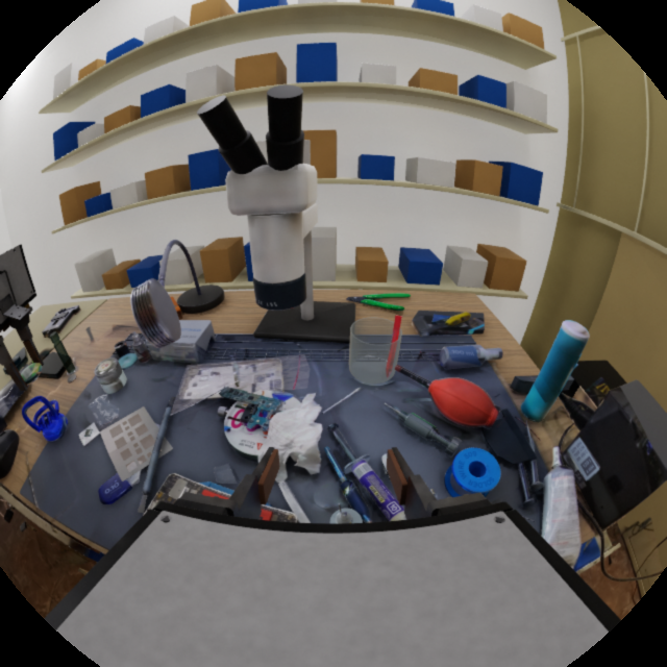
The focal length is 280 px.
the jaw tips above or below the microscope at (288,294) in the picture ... below
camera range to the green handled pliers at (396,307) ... 57.0 cm
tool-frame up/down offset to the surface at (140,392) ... 1.3 cm down
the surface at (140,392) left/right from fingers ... 30.6 cm to the left
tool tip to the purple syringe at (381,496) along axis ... 5.5 cm
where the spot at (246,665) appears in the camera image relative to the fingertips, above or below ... below
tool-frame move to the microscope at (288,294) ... 4.9 cm to the left, 12.4 cm up, 12.7 cm forward
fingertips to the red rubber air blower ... 13.4 cm to the right, 0.8 cm up, 14.1 cm forward
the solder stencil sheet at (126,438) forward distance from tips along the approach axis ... 10.4 cm
